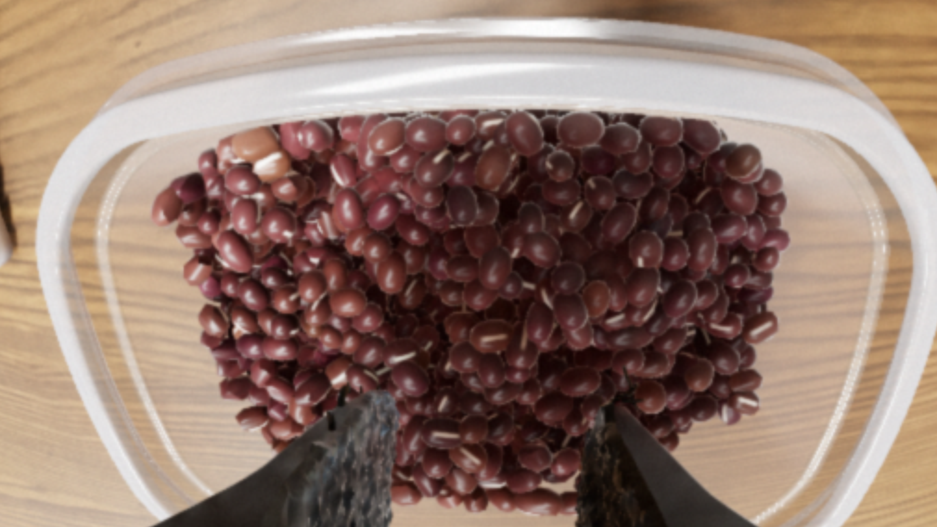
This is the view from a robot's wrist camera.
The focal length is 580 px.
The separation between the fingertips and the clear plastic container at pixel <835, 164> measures 0.07m.
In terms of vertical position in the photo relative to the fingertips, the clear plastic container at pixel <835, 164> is further up.
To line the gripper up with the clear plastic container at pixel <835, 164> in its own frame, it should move 0.05m to the right and 0.05m up.
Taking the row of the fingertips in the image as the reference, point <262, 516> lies below it.
